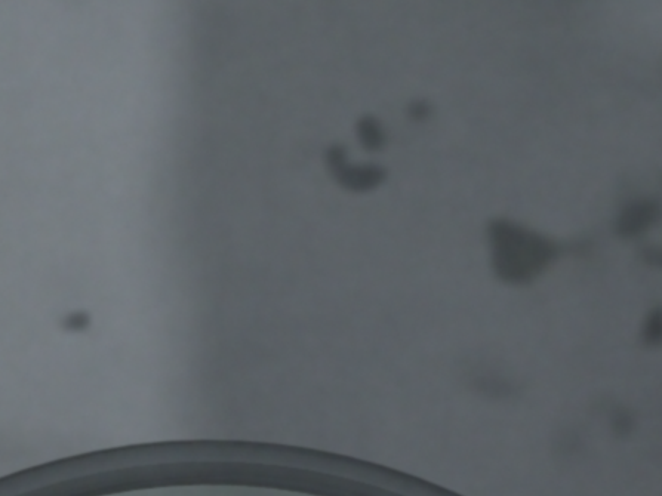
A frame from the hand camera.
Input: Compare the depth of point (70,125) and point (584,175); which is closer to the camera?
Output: Point (584,175).
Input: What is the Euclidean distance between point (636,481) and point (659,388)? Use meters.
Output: 0.017m.
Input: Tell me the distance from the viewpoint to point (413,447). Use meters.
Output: 0.226m.
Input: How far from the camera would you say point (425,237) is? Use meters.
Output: 0.231m.
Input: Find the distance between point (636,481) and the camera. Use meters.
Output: 0.211m.
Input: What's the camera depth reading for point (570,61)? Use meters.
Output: 0.226m.
